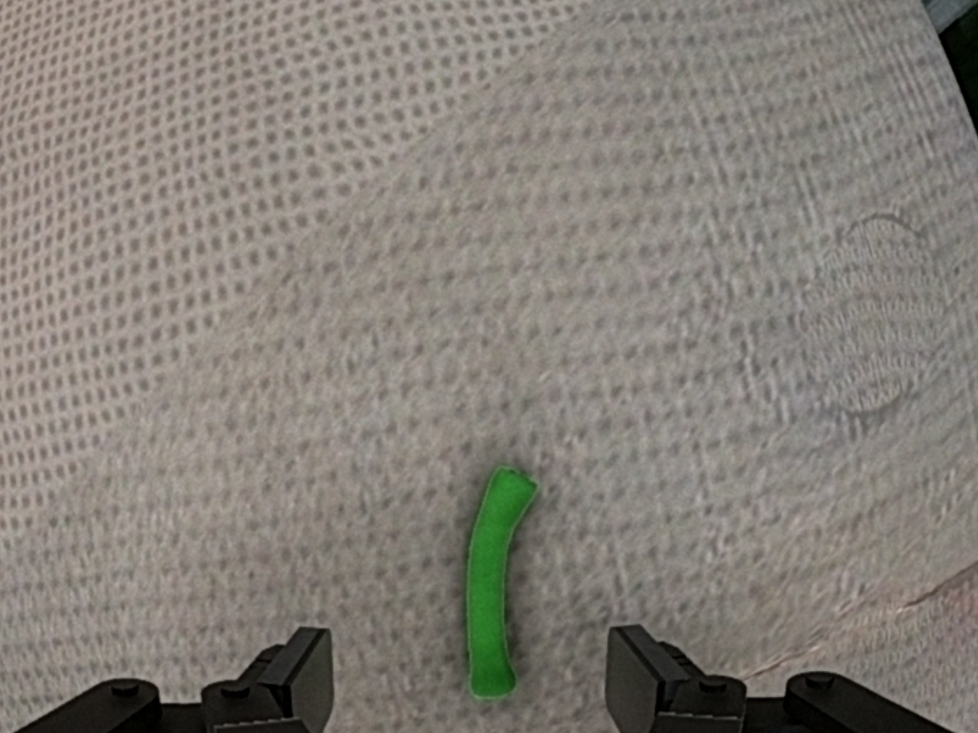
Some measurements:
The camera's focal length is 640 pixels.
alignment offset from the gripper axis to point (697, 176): Right by 0.089 meters and up by 0.148 meters
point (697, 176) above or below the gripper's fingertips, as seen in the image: Above
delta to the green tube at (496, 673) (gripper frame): Right by 0.010 meters, down by 0.027 meters and forward by 0.061 meters
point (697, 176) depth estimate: 0.225 meters
